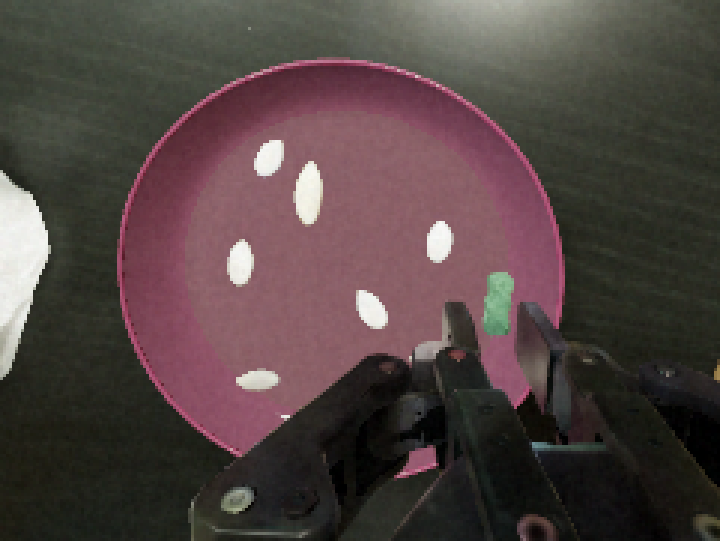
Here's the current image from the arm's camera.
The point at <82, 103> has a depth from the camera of 8 inches.
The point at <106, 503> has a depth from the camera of 11 inches.
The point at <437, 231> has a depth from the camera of 8 inches.
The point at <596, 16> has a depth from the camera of 7 inches.
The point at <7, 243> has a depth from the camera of 9 inches.
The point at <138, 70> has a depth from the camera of 8 inches.
